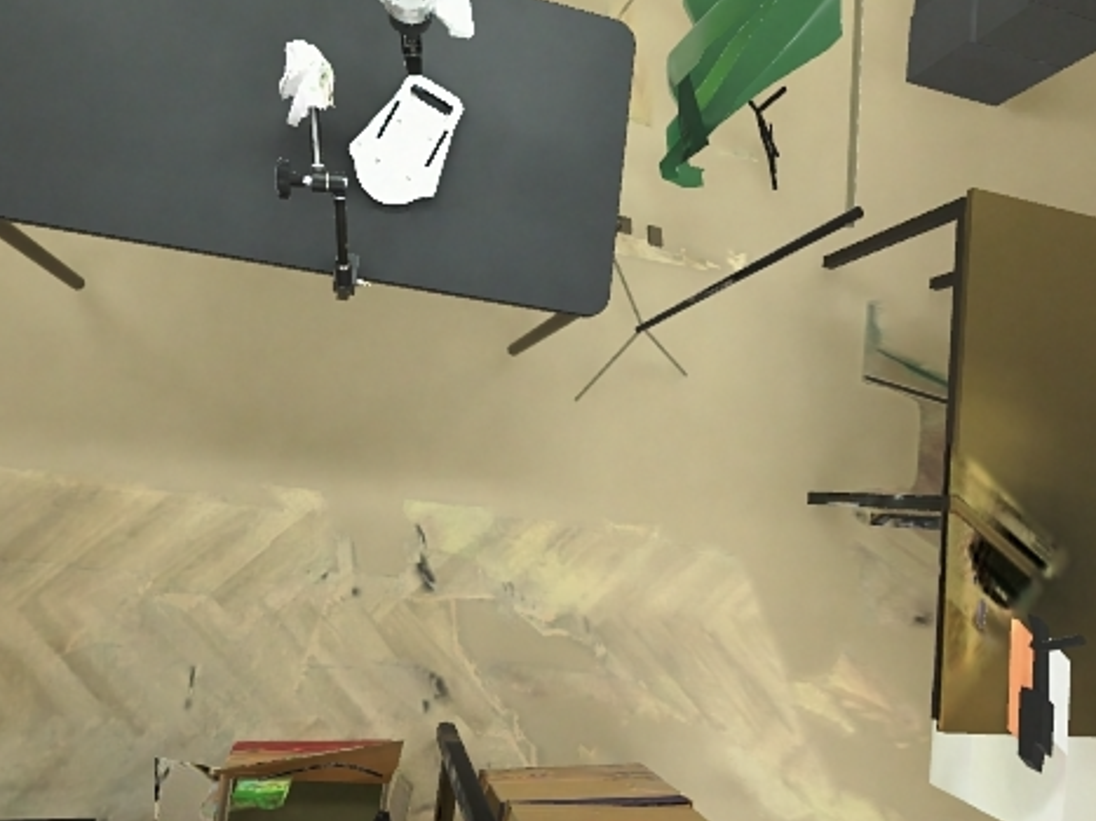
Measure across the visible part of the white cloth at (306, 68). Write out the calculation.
True span ≈ 12.4 cm
Edges: (306, 42), (306, 114)
Apparent span = 114 − 42 = 72 px
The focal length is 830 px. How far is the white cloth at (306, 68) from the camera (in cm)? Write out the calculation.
Depth = focal length × true span ÷ apparent span = 830 × 12.4 ÷ 72 = 142.9 cm
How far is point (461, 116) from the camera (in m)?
1.772
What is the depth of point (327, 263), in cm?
167.4
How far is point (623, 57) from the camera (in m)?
1.886
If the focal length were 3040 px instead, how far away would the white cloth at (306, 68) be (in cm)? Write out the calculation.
Depth = focal length × true span ÷ apparent span = 3040 × 12.4 ÷ 72 = 523.6 cm
